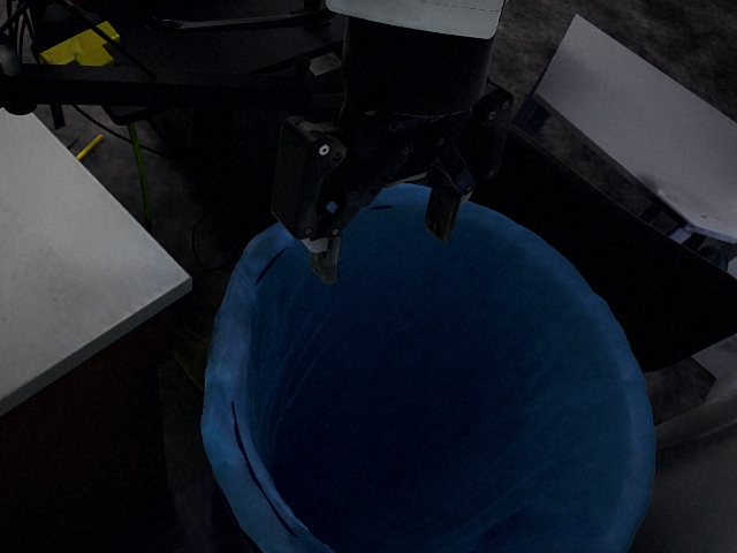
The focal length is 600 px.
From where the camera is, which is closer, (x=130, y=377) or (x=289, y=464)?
(x=130, y=377)

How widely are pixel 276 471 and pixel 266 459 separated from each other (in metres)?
0.086

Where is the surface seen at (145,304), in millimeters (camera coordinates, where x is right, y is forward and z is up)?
(-221, 596, -28)

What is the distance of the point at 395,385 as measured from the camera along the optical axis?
44.59 inches

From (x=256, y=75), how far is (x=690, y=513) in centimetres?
75.0

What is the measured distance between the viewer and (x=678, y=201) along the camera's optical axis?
5.042 feet

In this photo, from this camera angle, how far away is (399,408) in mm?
1173

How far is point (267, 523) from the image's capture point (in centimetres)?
55.4

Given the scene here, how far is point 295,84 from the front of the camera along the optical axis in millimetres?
551

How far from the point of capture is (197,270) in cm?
160.3

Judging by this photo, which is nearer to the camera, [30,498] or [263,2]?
[30,498]

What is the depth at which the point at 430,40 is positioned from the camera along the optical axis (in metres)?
0.262

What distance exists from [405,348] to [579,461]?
370mm

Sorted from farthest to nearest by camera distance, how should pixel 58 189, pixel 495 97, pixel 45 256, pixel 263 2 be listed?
pixel 263 2 > pixel 58 189 > pixel 45 256 > pixel 495 97

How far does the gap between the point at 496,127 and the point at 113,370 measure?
0.520 metres

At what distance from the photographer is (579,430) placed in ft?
2.579

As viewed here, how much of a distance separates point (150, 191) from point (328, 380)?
89.4 cm

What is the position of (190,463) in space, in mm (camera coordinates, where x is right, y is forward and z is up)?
(-400, 1349, -421)

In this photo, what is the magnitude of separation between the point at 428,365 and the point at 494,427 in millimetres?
158

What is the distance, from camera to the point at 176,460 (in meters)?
1.345

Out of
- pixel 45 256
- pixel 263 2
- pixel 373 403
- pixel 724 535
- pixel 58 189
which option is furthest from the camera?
pixel 373 403

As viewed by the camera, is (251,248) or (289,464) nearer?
(251,248)

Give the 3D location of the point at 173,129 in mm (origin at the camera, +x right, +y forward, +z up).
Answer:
(-522, 1606, 393)
